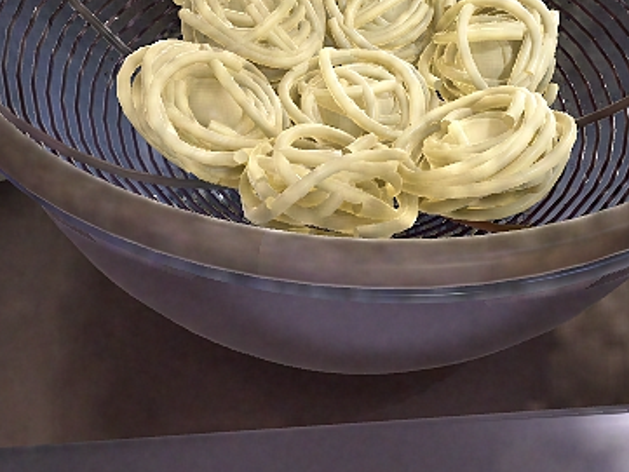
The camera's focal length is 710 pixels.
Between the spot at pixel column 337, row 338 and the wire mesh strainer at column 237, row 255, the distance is 3.3 cm.
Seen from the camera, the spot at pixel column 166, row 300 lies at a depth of 13.0 cm.
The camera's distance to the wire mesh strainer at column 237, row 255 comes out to 9.6 cm.
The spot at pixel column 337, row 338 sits 12.2 cm from the camera.
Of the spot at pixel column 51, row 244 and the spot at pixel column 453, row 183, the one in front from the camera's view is the spot at pixel column 453, row 183.
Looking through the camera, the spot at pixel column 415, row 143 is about 17.4 cm away.
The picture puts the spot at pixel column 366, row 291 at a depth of 10.2 cm.
